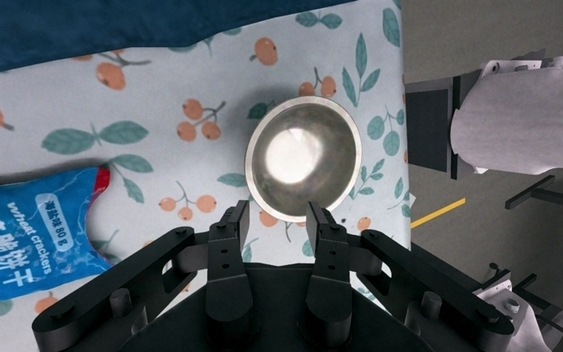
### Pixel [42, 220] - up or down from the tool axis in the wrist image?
down

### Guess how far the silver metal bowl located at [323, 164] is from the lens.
~11.1 inches

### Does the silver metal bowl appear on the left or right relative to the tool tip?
right

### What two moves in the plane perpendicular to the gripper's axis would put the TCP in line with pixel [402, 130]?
right 7.2 inches / up 2.0 inches

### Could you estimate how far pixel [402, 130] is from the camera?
~12.6 inches

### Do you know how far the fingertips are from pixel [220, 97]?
~5.7 inches

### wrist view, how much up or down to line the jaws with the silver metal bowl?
up 0.4 inches

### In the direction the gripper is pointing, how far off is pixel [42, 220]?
~1.0 inches

